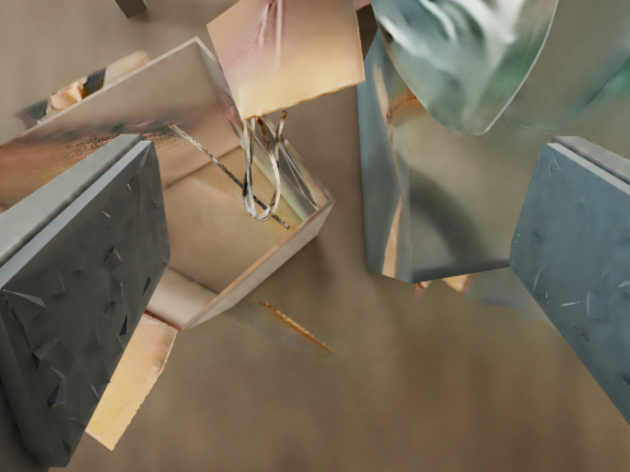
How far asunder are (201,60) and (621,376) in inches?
19.11

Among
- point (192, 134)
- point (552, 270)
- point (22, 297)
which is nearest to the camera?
point (22, 297)

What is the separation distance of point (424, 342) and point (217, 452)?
1.311 feet

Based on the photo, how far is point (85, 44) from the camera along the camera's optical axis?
78.6cm

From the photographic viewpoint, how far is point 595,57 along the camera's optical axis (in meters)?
0.464

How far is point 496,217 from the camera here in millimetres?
487

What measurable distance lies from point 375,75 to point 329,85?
0.304 metres

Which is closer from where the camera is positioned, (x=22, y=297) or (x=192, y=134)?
(x=22, y=297)

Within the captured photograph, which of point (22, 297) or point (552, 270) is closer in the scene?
point (22, 297)

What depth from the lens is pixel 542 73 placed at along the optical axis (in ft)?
1.548

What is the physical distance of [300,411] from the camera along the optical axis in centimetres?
75.0

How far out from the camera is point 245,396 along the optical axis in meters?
0.748

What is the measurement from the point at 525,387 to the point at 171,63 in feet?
2.424

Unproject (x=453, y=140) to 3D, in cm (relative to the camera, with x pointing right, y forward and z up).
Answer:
(14.9, 49.0, 10.7)

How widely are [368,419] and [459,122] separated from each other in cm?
55.7

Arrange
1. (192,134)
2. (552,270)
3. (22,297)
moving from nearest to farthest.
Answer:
1. (22,297)
2. (552,270)
3. (192,134)

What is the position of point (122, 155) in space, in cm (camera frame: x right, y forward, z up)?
(-3.0, 6.3, 1.2)

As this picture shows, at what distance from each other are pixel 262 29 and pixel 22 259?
0.413 m

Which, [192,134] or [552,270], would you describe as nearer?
[552,270]

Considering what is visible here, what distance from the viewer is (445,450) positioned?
754 mm

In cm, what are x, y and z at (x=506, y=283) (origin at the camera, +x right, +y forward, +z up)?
(32.2, 78.0, -8.0)

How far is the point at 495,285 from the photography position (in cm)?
77.9

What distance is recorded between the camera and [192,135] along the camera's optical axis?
62.8 cm
